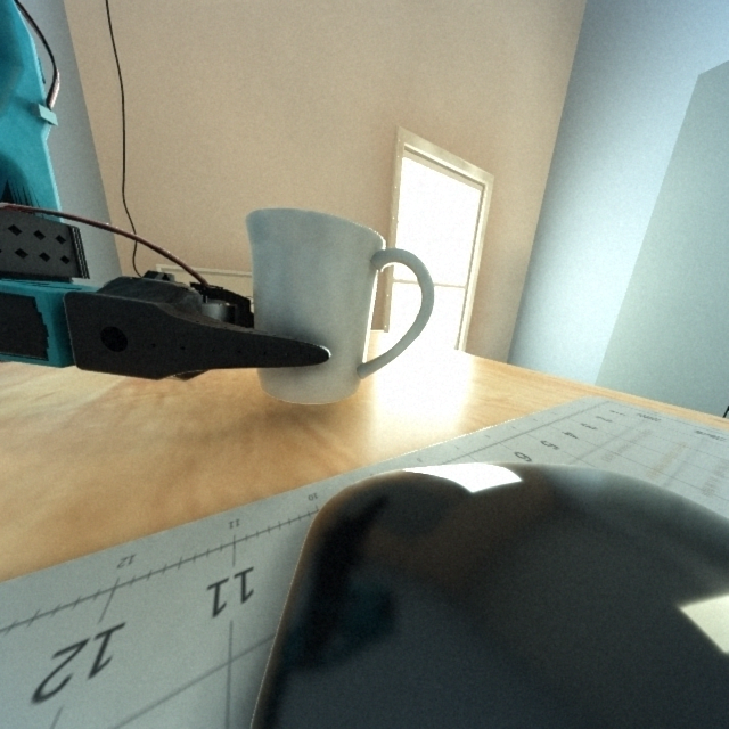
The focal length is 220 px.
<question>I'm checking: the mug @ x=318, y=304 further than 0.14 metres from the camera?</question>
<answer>no</answer>
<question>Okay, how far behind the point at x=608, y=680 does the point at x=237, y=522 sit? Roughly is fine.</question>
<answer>Seen from the camera, the point at x=237, y=522 lies further off than the point at x=608, y=680 by about 0.05 metres.</answer>
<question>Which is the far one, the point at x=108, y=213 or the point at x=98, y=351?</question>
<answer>Of the point at x=108, y=213 and the point at x=98, y=351, the one sitting further away is the point at x=108, y=213.</answer>
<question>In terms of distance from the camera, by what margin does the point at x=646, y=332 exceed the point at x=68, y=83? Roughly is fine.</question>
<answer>Taking the point at x=68, y=83 as the reference, the point at x=646, y=332 is farther away by 0.57 metres.</answer>
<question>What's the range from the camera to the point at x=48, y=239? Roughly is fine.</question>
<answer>Relative to the camera, the point at x=48, y=239 sits at a depth of 0.12 metres.</answer>
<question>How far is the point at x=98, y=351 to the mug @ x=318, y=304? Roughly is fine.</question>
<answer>In the real scene, the point at x=98, y=351 and the mug @ x=318, y=304 are separated by 0.09 metres, point to point.</answer>
